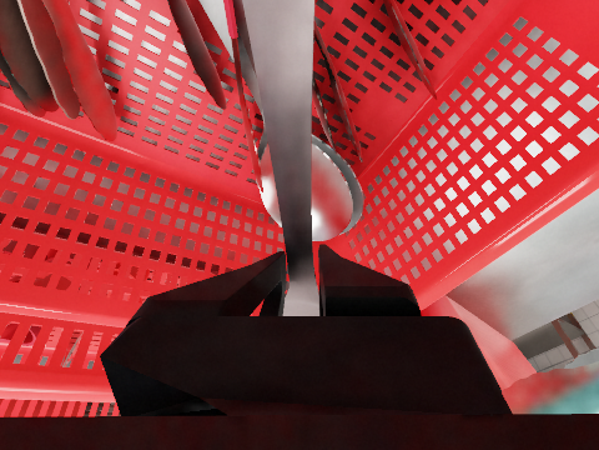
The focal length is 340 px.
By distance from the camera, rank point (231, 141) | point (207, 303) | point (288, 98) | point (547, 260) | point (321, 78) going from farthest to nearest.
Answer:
point (547, 260)
point (231, 141)
point (321, 78)
point (288, 98)
point (207, 303)

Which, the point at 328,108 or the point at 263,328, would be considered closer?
the point at 263,328

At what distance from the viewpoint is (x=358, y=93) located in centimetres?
25.6

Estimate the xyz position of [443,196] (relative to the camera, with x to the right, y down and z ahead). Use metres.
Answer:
(0.107, -0.021, 0.243)

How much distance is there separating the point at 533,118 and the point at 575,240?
0.248 meters

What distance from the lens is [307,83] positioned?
9.2 centimetres

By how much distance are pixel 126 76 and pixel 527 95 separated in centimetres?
26.1

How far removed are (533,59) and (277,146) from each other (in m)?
0.256

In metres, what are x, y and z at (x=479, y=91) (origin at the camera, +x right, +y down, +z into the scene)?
(0.147, -0.108, 0.264)

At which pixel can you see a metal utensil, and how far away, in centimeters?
(285, 54), 9.0 centimeters

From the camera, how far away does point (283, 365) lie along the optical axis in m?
0.062

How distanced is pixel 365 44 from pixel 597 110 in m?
0.144

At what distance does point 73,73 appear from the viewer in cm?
19.9

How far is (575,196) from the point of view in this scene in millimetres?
183

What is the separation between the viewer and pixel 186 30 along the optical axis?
0.627 ft

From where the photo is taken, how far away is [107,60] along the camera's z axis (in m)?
0.233

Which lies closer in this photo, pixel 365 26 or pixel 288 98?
pixel 288 98

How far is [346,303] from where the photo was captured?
69 mm
